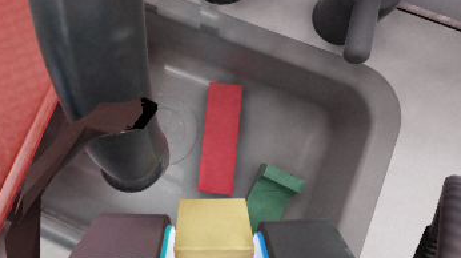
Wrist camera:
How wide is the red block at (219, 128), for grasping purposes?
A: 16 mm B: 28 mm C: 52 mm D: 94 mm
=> B
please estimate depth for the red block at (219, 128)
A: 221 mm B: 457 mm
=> A
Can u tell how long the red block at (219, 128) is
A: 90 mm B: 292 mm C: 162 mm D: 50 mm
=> A
